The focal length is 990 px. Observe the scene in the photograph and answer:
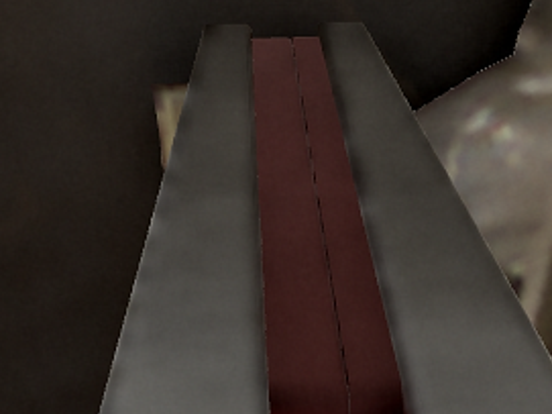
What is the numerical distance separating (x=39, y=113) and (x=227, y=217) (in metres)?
0.051

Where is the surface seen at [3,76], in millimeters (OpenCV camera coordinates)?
(-25, -12, 92)

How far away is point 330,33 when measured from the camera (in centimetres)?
7.1

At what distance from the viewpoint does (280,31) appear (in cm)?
9.4

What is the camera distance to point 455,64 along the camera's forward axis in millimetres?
94

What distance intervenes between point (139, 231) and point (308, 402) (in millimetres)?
58

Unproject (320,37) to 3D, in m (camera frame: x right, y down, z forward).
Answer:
(0.003, -0.012, 0.072)

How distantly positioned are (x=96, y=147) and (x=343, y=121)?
0.040 meters

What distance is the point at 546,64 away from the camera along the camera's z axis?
84 mm

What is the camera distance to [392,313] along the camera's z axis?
40 millimetres

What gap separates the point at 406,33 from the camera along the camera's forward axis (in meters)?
0.094

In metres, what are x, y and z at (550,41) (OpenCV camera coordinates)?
(0.024, -0.014, 0.084)

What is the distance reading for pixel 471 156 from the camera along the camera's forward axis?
0.274 ft

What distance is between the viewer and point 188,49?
93 millimetres

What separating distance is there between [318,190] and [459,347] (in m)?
0.015

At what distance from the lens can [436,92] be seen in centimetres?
9.4
